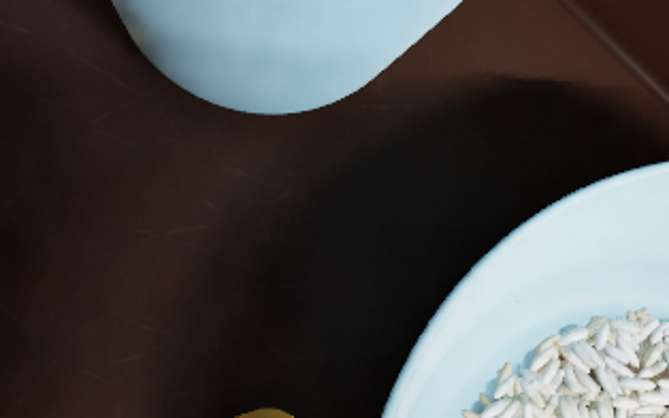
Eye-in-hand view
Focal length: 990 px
Question: Not the pixel distance, the real one: how far is the spot at pixel (352, 186) from the spot at pixel (124, 101)?
[A] 0.096 m
[B] 0.045 m
Answer: [B]

Question: Find the real distance, not the image one, between the spot at pixel (226, 314) and the spot at pixel (352, 246).
[A] 0.013 m
[B] 0.026 m
[C] 0.006 m
[D] 0.054 m
Answer: [B]

Question: How far into the scene is the spot at pixel (380, 233), counting from the camera?
[A] 0.317 m
[B] 0.184 m
Answer: [B]

Question: From where this photo was taken, how far away is the spot at pixel (352, 246)?
[A] 0.092 m
[B] 0.364 m
[C] 0.727 m
[D] 0.183 m
Answer: [D]

